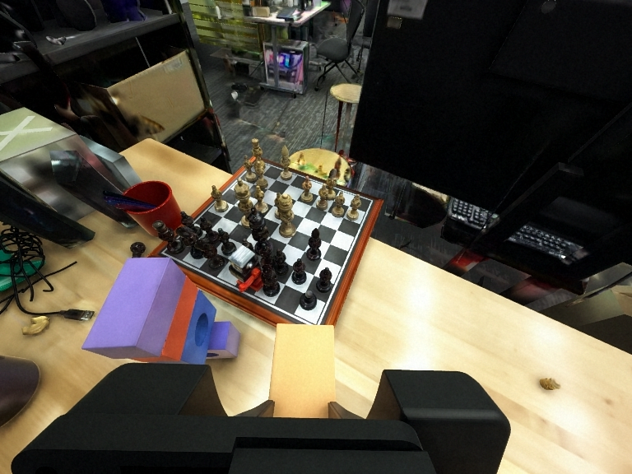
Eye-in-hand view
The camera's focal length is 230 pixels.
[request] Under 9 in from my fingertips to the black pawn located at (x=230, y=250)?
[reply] No.
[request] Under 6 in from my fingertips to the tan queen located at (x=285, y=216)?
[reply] No.
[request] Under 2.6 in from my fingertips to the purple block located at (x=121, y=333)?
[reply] No.
